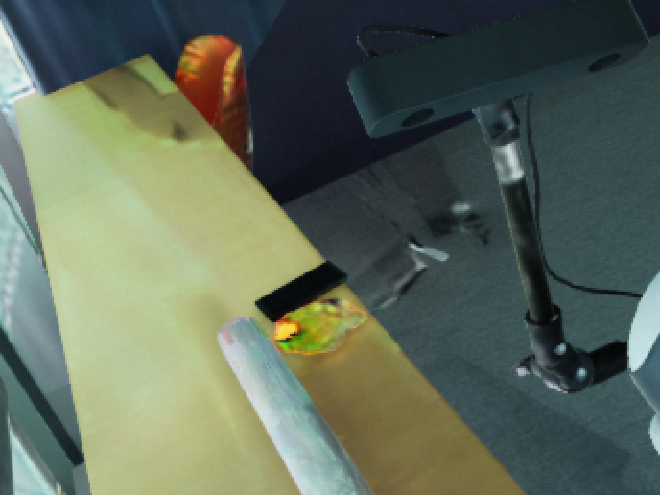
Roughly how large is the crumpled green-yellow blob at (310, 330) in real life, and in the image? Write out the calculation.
Real span ≈ 13.1 cm
Opposite edges: (280, 343), (361, 310)
Apparent span = √((361 - 280)² + (343 - 310)²) = 87 px
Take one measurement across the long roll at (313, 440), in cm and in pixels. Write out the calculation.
Real span ≈ 6.7 cm
Opposite edges: (284, 462), (331, 429)
Apparent span = √((331 - 284)² + (462 - 429)²) = 57 px
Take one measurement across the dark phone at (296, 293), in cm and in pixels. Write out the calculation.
Real span ≈ 14.6 cm
Opposite edges: (263, 312), (341, 268)
Apparent span = √((341 - 263)² + (312 - 268)²) = 90 px
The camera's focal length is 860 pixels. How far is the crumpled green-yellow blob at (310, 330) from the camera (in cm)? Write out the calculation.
Depth = focal length · real span / apparent span = 860 · 13.1 / 87 = 129.5 cm
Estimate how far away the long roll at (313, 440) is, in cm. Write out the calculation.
Depth = focal length · real span / apparent span = 860 · 6.7 / 57 = 101.1 cm
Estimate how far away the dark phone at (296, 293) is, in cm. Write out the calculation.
Depth = focal length · real span / apparent span = 860 · 14.6 / 90 = 139.5 cm
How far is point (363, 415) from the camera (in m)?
1.126
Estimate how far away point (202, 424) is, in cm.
120.3
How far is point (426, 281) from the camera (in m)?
2.562
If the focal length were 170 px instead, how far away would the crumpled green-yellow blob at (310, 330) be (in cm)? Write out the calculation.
Depth = focal length · real span / apparent span = 170 · 13.1 / 87 = 25.6 cm
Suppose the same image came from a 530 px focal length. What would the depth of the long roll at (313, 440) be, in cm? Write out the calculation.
Depth = focal length · real span / apparent span = 530 · 6.7 / 57 = 62.3 cm
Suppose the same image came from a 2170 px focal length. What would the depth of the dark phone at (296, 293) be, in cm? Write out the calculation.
Depth = focal length · real span / apparent span = 2170 · 14.6 / 90 = 352.0 cm
